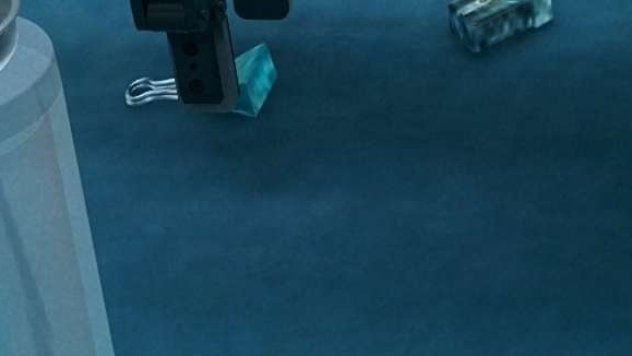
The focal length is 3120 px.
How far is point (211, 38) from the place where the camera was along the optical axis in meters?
1.127

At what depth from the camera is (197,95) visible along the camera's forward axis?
1137mm

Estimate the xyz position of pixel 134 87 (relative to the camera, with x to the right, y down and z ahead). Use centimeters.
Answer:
(-7.0, -3.5, 120.0)

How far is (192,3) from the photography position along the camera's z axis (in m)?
1.094

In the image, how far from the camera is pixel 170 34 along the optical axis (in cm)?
112.5

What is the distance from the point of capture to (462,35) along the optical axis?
47.10 inches

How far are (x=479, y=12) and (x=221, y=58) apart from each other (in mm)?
114

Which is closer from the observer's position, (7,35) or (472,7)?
(7,35)

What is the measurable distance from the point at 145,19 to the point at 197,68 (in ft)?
0.123

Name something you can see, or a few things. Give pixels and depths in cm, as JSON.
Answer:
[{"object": "small pencil sharpener", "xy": [511, 15], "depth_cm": 119.3}]

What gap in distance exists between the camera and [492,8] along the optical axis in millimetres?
1193

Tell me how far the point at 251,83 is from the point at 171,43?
0.174ft

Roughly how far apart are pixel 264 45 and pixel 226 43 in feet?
0.197

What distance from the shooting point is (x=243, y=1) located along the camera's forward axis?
120.4 cm

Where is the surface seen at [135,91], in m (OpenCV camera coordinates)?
(-0.069, -0.033, 1.200)

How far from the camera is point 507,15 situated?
3.908ft
